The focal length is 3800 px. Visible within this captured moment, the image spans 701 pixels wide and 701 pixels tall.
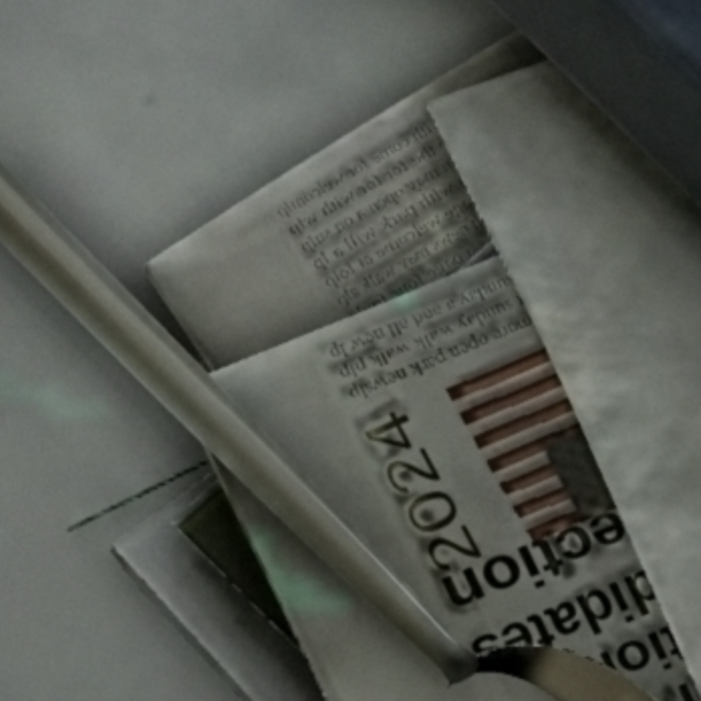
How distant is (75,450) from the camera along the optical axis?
0.593m

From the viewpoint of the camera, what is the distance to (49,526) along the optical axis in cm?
58.8

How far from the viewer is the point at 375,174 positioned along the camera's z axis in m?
0.604

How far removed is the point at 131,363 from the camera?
576 mm

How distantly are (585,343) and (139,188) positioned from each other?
7.8cm

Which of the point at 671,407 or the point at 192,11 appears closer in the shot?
the point at 671,407

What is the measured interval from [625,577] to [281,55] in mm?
107

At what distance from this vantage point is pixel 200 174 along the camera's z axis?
60.9 centimetres

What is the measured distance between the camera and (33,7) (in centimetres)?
61.7

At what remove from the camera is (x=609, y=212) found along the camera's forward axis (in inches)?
23.34

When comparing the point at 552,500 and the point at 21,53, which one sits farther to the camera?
the point at 21,53

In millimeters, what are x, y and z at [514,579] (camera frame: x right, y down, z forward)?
(25, 34, 570)

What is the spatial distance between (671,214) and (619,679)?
0.078 metres

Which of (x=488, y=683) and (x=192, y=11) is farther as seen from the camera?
(x=192, y=11)

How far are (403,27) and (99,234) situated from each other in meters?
0.061

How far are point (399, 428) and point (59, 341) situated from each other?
5.8cm

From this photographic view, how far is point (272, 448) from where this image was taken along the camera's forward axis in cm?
57.1

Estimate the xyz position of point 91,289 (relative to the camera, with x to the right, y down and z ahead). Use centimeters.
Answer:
(-3.9, -0.9, 57.8)

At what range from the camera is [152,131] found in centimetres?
61.1

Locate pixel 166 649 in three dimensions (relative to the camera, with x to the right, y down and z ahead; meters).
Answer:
(-0.028, 0.046, 0.583)

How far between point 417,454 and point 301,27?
0.082 m
